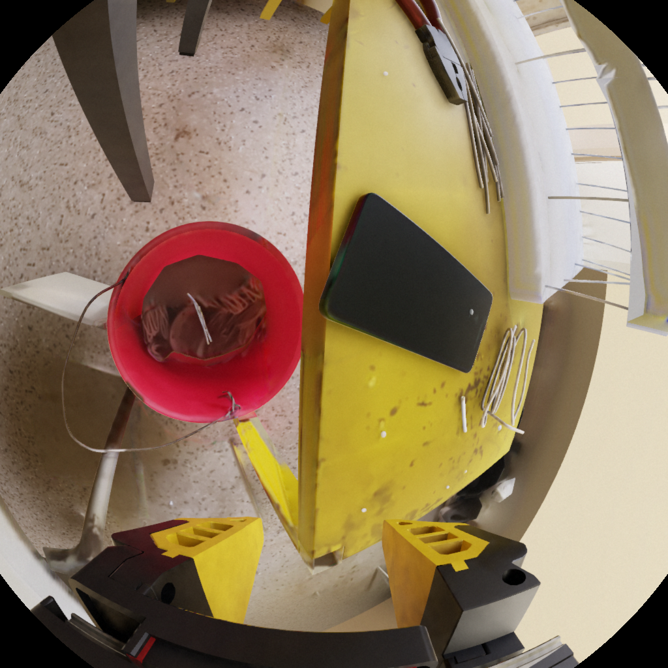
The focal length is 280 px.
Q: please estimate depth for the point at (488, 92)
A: 16.6 centimeters.
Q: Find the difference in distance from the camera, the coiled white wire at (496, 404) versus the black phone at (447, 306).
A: 4.4 centimeters.
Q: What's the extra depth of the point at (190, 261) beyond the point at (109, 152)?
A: 19.1 centimeters.
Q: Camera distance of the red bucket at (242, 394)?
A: 41.1 centimeters.
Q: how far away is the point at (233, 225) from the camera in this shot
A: 32.3 centimeters.
